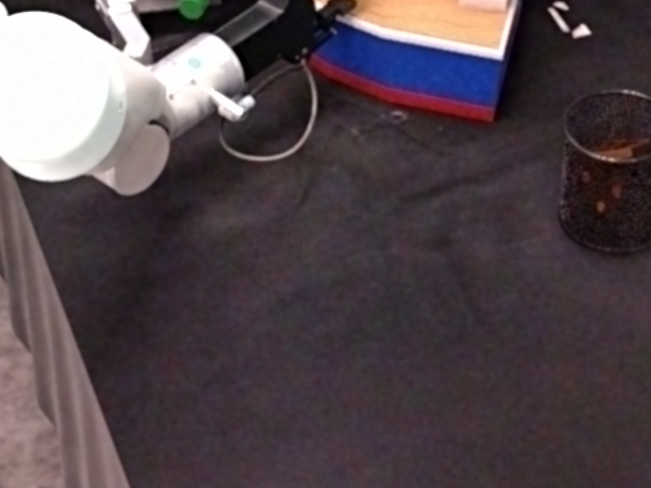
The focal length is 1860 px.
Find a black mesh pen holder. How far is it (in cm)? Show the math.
Location: (640, 235)
Endpoints: (614, 254), (621, 89)
Size in the image = √((621 − 614)² + (254 − 89)²) = 165 px
Actual size ≈ 12.8 cm
Depth = focal length × actual size ÷ size in the image = 1860 × 12.8 ÷ 165 = 144.3 cm
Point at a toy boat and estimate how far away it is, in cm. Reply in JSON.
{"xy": [424, 47], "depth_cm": 154.5}
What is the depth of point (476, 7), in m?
1.56
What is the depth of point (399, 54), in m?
1.56
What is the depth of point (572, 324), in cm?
139.0
